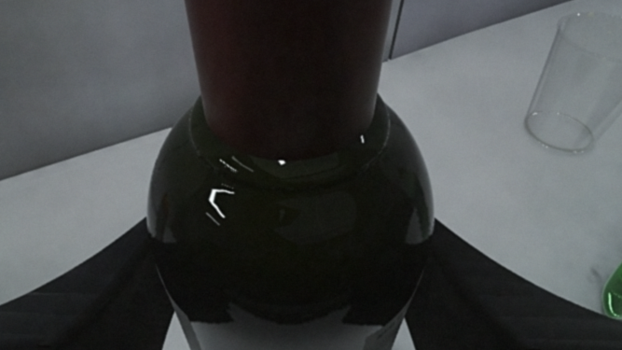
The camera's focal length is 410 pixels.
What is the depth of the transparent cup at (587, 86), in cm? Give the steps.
Actual size ≈ 11.4 cm
Edge pixels: (565, 152), (612, 14)
Apparent size = √((612 - 565)² + (152 - 14)²) = 146 px
Depth = focal length × actual size / apparent size = 410 × 11.4 / 146 = 32.0 cm
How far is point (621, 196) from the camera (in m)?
0.312
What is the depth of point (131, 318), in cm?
8.1
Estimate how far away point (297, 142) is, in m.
0.060
